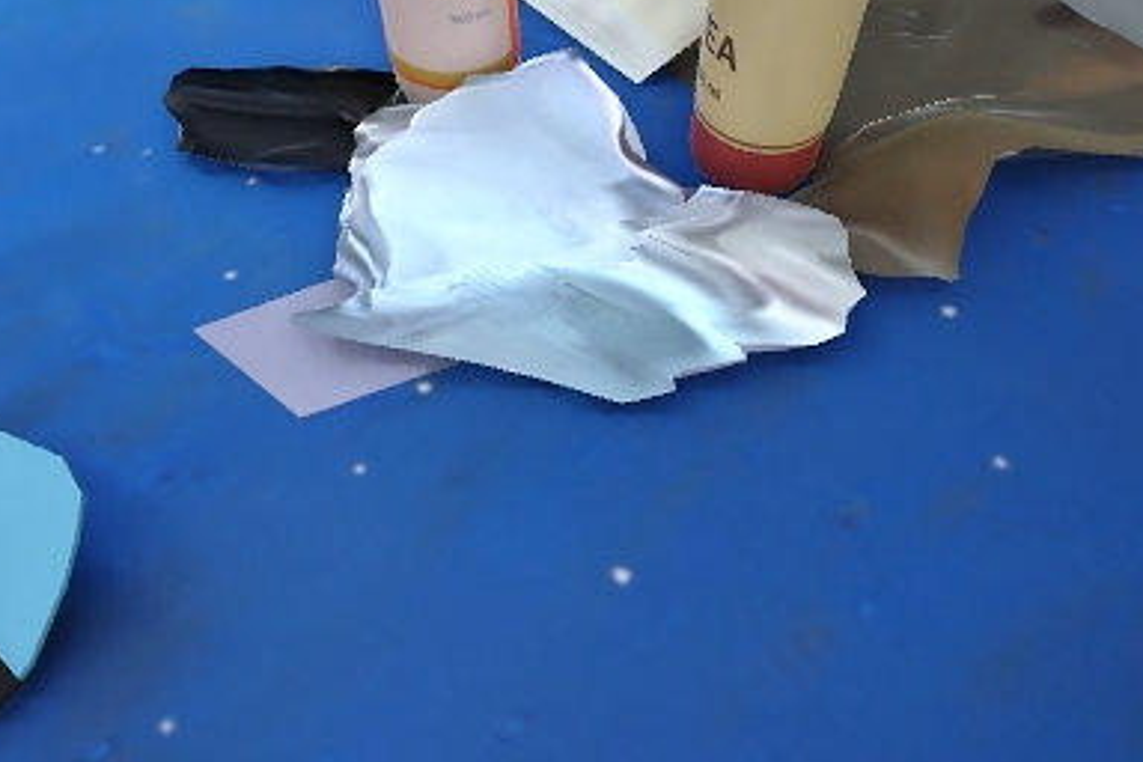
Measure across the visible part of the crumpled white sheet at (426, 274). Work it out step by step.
Actual size ≈ 23.9 cm
Edge pixels: (205, 339), (723, 189)
Size in pixels = √((723 - 205)² + (339 - 189)²) = 539 px
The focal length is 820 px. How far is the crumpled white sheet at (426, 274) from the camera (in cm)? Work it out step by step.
Depth = focal length · actual size / size in pixels = 820 · 23.9 / 539 = 36.4 cm
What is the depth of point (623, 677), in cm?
28.7
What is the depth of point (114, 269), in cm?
37.0
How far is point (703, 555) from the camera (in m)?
0.312
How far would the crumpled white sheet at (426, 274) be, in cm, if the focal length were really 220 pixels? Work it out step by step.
Depth = focal length · actual size / size in pixels = 220 · 23.9 / 539 = 9.8 cm
